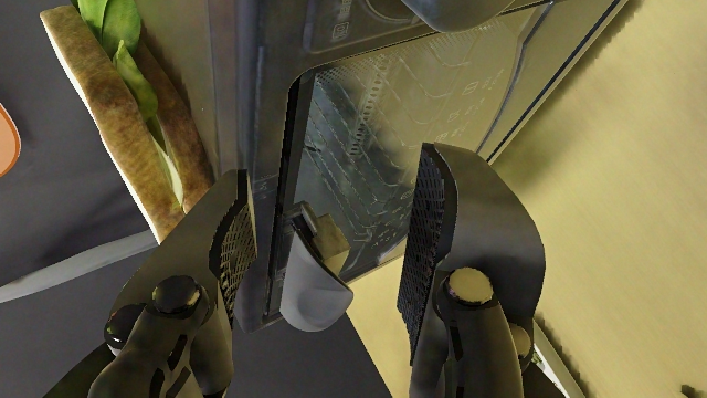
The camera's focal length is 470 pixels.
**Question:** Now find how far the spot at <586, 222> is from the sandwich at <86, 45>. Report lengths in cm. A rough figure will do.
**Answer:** 29 cm

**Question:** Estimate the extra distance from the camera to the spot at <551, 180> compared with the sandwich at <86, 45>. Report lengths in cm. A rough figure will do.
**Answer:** 10 cm

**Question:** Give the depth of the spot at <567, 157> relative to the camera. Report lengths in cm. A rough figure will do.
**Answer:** 29 cm

